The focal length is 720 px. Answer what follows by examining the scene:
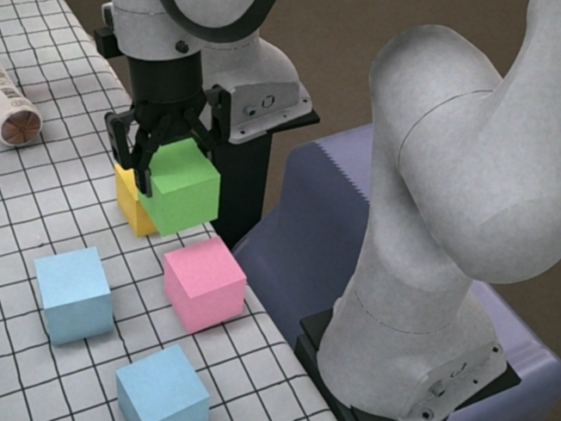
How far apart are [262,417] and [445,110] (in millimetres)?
396

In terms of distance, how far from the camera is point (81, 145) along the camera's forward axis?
1.039m

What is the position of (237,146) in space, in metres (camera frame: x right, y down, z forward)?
(-0.066, -0.098, 1.118)

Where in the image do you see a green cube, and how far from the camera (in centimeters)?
[173, 186], 77.7 centimeters

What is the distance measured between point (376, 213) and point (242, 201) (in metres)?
0.575

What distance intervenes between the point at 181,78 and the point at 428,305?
1.059 feet

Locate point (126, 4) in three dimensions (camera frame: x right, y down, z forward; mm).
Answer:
(-143, -190, 669)

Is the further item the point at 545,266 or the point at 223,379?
the point at 223,379

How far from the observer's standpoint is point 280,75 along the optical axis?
108.1cm

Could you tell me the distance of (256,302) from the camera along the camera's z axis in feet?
2.891

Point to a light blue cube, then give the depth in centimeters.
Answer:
(160,392), 70.4 centimeters

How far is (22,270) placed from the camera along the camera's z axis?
0.869 m

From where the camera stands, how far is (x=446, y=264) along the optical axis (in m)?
0.647

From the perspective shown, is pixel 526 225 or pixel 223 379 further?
pixel 223 379

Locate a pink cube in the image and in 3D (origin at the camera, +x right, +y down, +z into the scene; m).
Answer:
(214,290), at (-0.073, 0.089, 0.801)

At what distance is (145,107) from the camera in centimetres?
74.0

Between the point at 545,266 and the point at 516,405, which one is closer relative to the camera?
the point at 545,266

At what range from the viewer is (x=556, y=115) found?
0.505m

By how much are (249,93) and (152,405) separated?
20.39 inches

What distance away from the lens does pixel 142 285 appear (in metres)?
0.877
